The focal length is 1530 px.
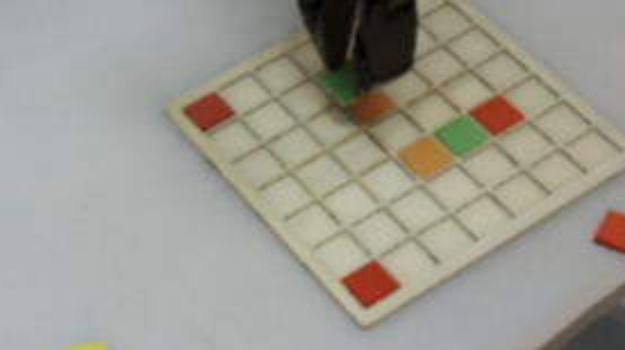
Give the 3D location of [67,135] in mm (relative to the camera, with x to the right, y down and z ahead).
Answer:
(-161, -26, 998)

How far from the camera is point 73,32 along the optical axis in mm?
1059

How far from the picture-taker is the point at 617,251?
3.034ft

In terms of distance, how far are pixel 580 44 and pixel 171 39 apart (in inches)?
10.83

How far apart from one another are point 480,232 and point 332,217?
9.0cm

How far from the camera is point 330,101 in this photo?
1.007 metres

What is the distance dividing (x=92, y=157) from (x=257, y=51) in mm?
140

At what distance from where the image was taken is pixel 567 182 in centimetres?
95.7

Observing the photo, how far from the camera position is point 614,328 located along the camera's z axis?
1.778 metres

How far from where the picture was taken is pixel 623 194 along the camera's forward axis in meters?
0.953

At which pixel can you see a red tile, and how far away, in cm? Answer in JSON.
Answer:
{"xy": [369, 294], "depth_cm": 90.1}

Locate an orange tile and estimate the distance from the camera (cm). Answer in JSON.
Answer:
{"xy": [417, 157], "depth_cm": 96.8}

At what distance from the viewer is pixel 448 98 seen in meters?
1.002

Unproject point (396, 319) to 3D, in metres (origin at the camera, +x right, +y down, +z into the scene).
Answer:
(0.049, 0.085, 0.897)

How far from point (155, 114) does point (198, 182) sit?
0.220ft

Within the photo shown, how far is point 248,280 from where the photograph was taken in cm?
91.8

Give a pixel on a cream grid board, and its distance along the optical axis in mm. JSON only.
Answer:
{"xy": [407, 219], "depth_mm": 942}
